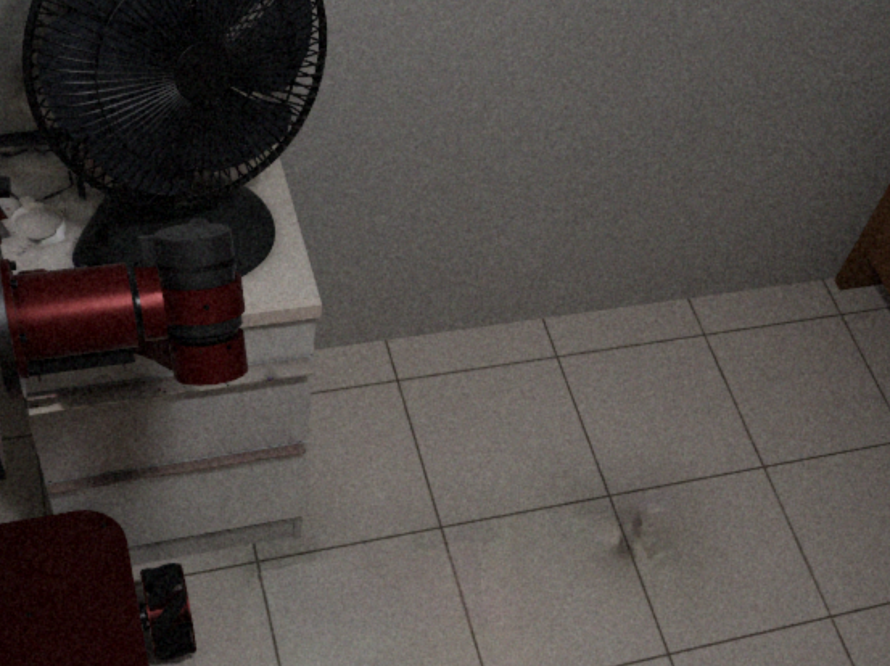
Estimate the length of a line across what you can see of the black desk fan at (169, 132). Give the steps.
True size: about 37.0 cm
Opposite edges: (40, 132), (297, 132)
Size in pixels = 297 - 40 = 257 px
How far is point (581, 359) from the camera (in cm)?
303.1
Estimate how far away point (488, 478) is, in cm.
280.3
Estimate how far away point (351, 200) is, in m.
2.531
